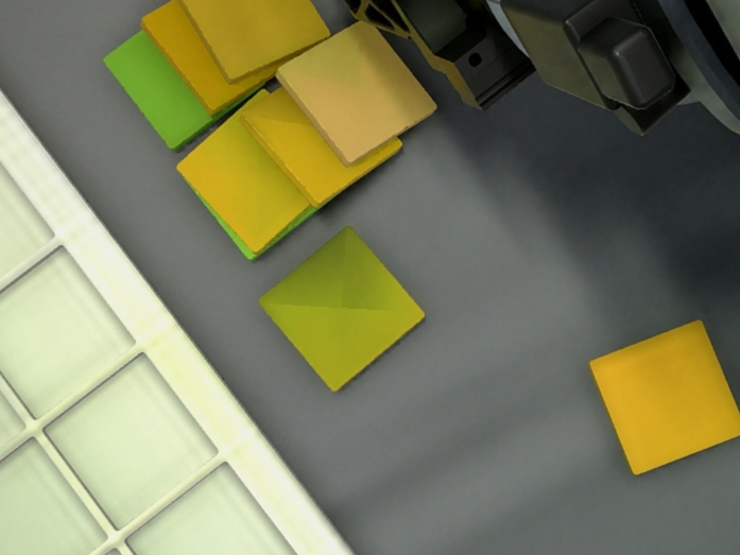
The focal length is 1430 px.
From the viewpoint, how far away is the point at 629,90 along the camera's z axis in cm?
17.7

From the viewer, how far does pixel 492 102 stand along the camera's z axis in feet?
0.81

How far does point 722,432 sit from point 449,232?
0.242 feet

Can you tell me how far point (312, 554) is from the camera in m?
0.31

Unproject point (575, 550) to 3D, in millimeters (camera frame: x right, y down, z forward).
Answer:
(45, 60, 313)

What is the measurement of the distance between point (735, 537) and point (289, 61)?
0.473 feet

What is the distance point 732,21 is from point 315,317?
175 millimetres

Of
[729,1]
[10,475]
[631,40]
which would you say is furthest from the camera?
[10,475]

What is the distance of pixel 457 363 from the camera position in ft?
1.04

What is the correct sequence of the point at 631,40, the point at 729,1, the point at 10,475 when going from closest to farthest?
the point at 729,1 < the point at 631,40 < the point at 10,475

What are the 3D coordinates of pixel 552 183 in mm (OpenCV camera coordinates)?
(41, -21, 323)

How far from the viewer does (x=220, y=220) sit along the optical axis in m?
0.32

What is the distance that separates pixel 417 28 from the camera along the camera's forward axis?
24.9cm

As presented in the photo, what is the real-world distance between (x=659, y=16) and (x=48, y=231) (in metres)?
0.18

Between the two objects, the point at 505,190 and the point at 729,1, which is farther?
the point at 505,190

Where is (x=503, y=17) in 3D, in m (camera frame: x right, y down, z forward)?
(0.020, -0.040, 0.219)

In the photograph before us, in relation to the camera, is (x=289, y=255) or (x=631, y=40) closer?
(x=631, y=40)

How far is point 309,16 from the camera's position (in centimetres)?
32.3

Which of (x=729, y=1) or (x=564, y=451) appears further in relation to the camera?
(x=564, y=451)

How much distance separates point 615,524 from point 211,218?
0.11 meters

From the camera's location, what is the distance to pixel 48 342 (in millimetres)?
317

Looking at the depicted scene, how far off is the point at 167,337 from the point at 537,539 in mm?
92

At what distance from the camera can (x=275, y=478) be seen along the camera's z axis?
0.31 m
